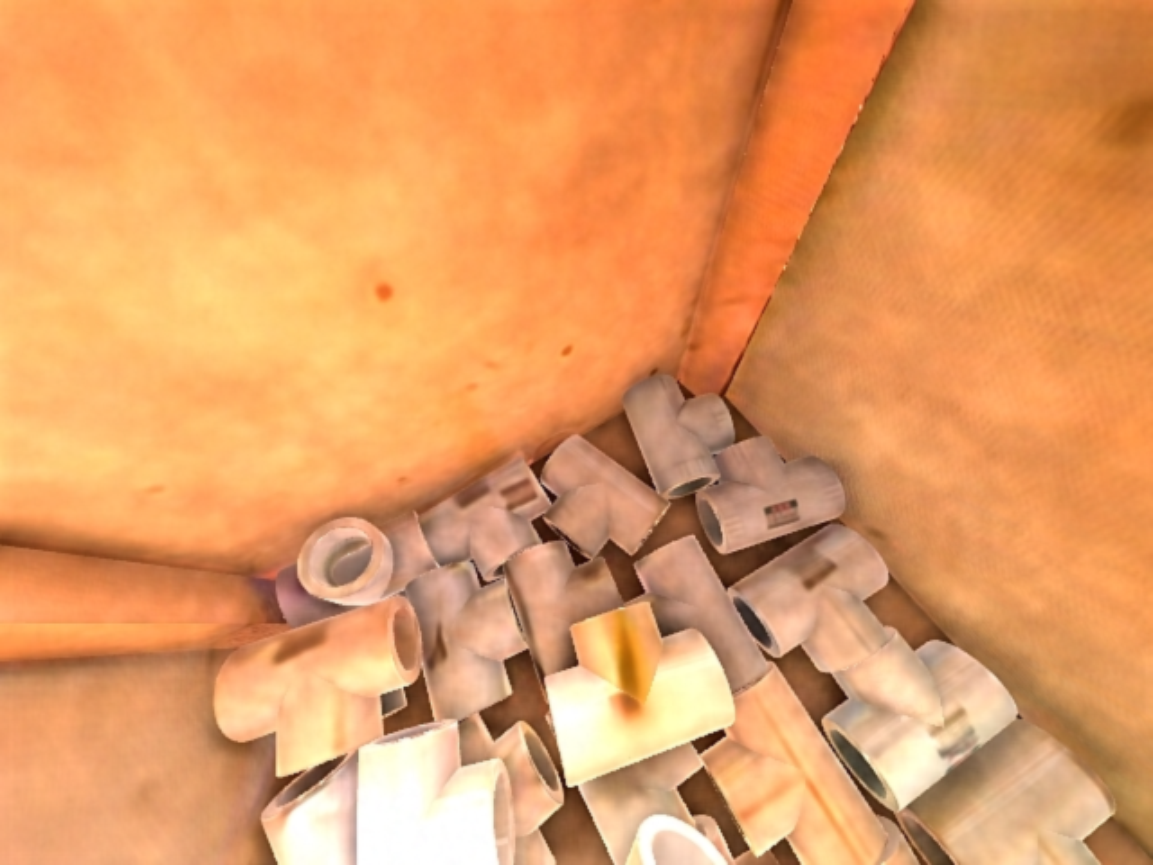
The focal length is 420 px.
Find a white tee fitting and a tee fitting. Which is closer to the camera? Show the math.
White tee fitting: at (667, 705), depth ≈ 14.0 cm
Tee fitting: at (579, 509), depth ≈ 20.0 cm
Comparison: 14.0 < 20.0
Closer to the camera: white tee fitting
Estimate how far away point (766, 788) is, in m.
0.15
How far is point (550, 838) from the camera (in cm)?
17.5
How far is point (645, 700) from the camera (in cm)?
14.0
